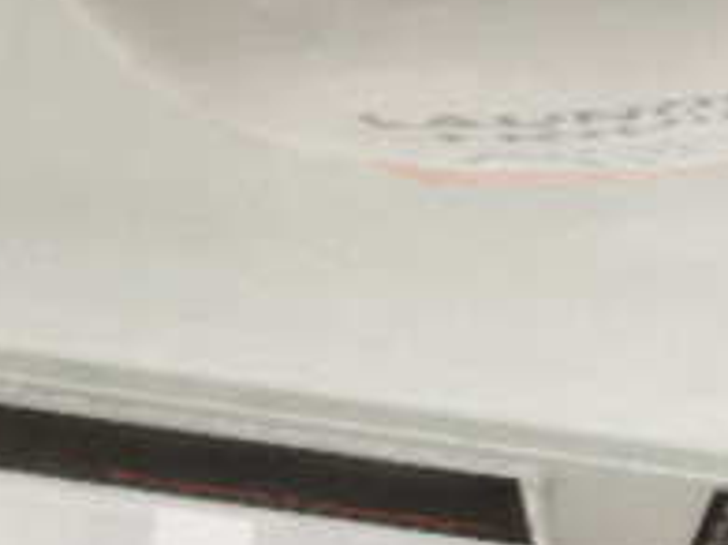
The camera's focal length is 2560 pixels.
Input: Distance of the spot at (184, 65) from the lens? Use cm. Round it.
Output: 29 cm
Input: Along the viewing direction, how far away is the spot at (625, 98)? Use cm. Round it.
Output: 30 cm
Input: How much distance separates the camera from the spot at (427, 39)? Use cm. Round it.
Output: 26 cm
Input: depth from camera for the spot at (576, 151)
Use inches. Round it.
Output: 14 in
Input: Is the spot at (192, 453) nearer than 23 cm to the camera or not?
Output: No
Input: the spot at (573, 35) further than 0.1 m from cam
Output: Yes
